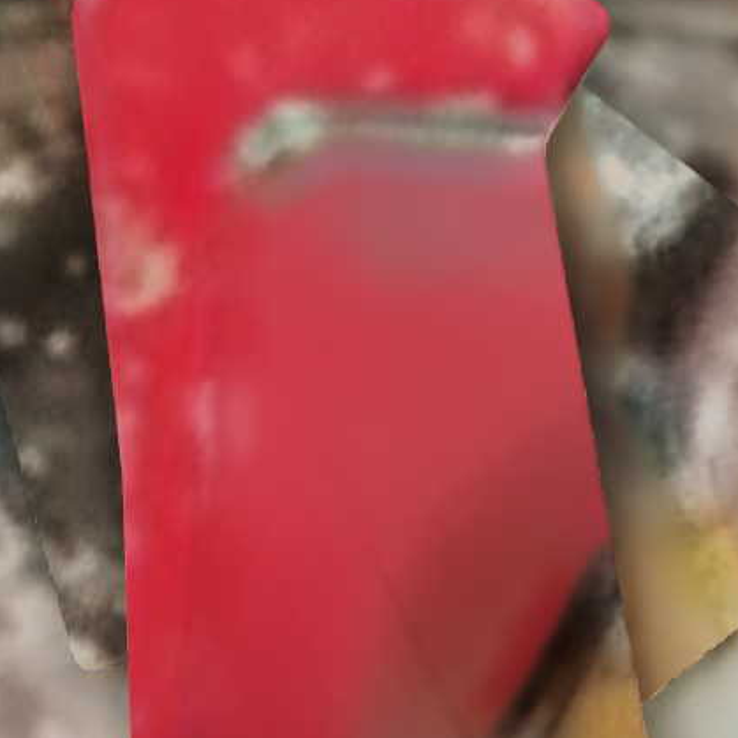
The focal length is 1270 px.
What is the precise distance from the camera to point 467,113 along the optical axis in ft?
0.42

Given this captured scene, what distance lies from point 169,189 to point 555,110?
39 millimetres

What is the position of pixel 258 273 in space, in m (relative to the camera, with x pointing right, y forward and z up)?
(-0.011, 0.126, 0.009)

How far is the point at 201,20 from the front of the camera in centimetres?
12.9

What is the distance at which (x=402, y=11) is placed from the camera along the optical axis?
5.10 inches

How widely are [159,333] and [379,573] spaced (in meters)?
0.03

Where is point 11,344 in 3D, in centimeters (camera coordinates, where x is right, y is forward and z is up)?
(-3.6, 13.0, 0.2)

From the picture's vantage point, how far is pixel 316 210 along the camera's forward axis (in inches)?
4.98

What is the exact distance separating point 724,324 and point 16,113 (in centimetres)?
7.7

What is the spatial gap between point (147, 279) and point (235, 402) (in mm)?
15

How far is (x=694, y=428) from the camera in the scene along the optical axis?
0.13m

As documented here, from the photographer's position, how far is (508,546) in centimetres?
12.2

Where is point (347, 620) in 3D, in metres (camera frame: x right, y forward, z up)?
(-0.002, 0.120, -0.024)

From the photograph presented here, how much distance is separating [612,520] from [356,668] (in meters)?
0.03

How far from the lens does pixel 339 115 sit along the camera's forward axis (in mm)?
128

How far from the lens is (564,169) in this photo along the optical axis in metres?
0.14

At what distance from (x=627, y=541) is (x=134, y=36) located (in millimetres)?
71

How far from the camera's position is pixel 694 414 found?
131 mm
